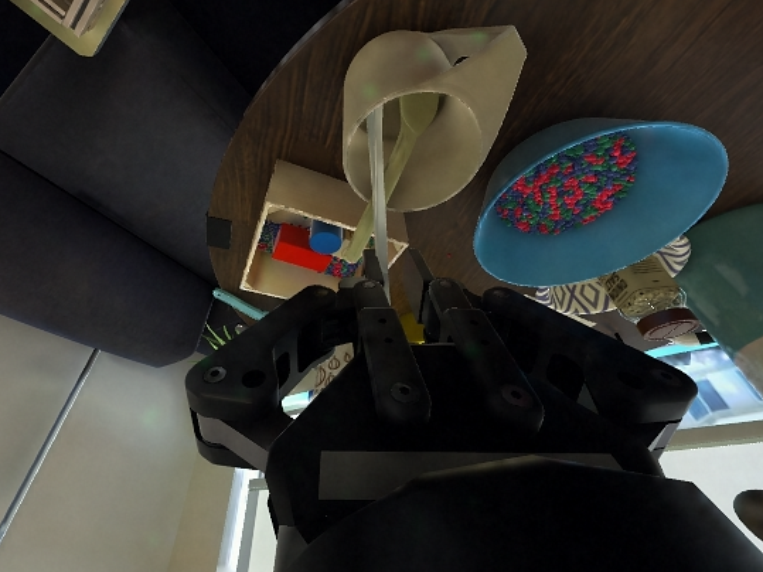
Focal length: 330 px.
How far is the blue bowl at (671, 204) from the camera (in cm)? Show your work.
Real size ≈ 17.7 cm
Edge pixels: (483, 201), (714, 201)
Size in the image = 714 − 483 = 231 px
Distance from the camera = focal length × real size ÷ size in the image = 330 × 17.7 ÷ 231 = 25.3 cm
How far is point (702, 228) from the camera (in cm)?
34.8
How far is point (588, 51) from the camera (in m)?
0.235
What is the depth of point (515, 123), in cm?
27.6
